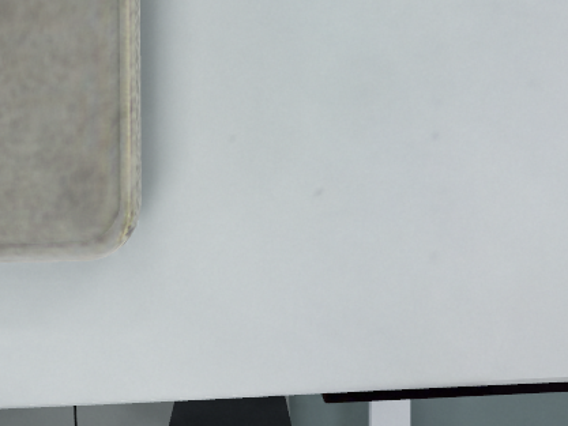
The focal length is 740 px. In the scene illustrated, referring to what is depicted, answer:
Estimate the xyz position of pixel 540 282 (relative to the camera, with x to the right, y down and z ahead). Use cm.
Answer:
(13.5, 3.6, 39.6)

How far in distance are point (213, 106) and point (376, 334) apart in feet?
0.480

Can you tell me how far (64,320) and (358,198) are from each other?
0.544 feet

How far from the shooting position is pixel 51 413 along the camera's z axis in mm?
1178

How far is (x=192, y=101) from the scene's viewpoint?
1.234 ft

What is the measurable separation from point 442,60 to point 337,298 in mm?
135

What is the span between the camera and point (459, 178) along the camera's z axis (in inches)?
15.31

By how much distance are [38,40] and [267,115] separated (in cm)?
12.0

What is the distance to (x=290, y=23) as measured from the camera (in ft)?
1.235

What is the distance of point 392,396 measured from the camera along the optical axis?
426 millimetres

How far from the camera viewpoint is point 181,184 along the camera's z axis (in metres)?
0.379

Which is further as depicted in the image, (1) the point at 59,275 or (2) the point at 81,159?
(1) the point at 59,275

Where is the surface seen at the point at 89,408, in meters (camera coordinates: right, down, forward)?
(-0.314, 0.316, 1.182)

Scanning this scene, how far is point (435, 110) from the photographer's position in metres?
0.385

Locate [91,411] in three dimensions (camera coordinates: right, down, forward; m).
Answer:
(-0.310, 0.320, 1.182)

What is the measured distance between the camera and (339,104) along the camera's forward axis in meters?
0.381

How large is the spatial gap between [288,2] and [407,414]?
3.109 ft

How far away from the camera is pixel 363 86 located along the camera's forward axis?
1.252 feet

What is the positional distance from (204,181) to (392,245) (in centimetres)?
10.3
